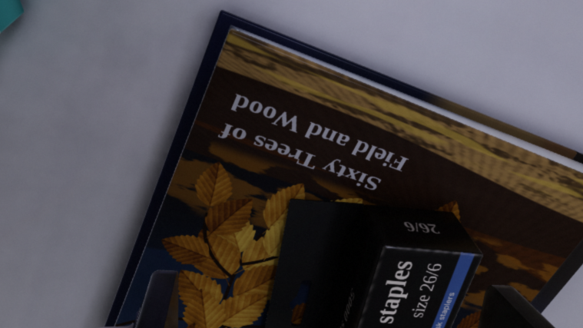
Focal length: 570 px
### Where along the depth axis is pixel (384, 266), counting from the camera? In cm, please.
21.3 centimetres

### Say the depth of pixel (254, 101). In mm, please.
208 millimetres

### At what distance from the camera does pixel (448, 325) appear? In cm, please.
23.0 centimetres

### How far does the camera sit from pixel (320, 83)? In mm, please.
208 millimetres

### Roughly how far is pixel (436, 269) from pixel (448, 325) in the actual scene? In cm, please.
3.1 centimetres

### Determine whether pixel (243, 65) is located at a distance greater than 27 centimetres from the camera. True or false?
false

